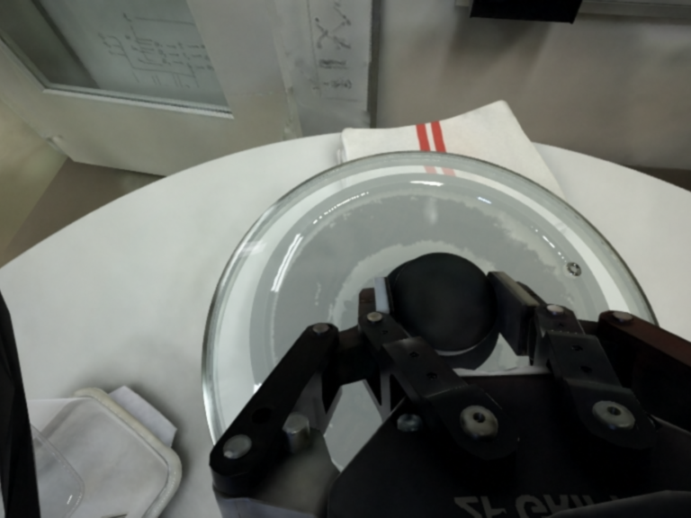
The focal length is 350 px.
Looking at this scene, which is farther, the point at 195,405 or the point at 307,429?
the point at 195,405

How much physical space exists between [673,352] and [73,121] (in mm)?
1489

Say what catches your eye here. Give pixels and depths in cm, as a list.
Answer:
- plastic container (143, 418): 23.4 cm

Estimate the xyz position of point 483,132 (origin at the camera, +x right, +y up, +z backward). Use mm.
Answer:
(127, 116, -319)

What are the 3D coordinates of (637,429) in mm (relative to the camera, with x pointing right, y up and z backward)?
(54, -31, -63)

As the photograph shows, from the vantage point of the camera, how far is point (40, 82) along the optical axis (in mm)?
1048

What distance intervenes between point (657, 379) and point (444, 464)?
7.5cm

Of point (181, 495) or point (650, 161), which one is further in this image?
point (650, 161)

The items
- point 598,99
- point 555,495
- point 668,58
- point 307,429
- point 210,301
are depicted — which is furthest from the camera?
point 598,99

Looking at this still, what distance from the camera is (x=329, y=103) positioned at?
1075 mm

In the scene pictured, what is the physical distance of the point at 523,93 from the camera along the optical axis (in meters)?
0.96

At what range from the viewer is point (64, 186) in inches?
52.04

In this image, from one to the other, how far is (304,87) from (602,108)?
0.85 metres

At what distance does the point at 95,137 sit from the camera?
1.19 metres

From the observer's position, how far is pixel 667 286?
27.2cm

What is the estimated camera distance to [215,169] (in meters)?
0.35

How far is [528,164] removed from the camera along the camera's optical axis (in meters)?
0.30

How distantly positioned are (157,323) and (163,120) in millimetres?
962
